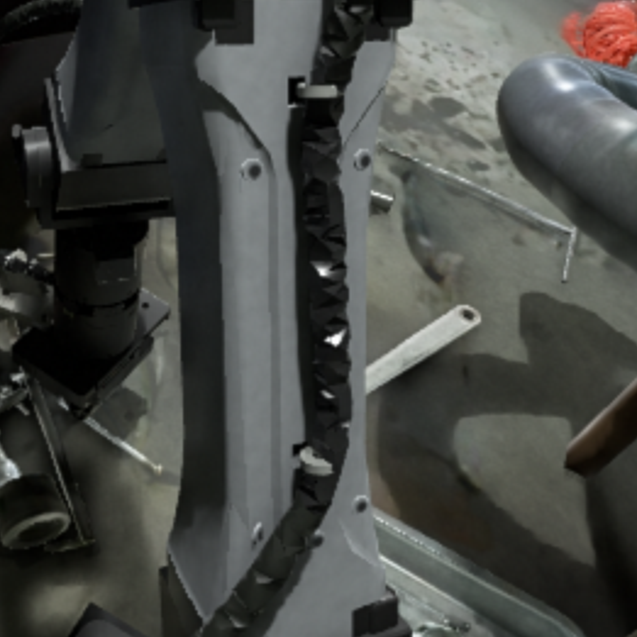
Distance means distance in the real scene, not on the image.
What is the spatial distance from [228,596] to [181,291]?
89 mm

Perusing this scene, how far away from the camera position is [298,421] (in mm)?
226

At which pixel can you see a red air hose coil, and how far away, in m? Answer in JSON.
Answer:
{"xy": [626, 25], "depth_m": 1.210}

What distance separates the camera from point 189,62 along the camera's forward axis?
0.184 metres

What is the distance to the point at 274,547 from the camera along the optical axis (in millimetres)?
226

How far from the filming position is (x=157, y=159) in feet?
1.295

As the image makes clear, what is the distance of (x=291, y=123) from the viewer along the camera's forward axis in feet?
0.644

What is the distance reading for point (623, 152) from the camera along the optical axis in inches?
15.05

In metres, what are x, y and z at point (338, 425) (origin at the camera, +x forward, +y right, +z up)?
(0.220, 0.004, -0.028)

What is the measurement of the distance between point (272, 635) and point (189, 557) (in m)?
0.034

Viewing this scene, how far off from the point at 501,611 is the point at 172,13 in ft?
1.790

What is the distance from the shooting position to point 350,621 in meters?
0.258

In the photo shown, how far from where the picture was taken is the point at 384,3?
19.7 cm

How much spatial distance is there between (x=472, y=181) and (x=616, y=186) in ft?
1.932

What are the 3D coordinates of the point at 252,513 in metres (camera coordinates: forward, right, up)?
(0.231, -0.020, -0.054)
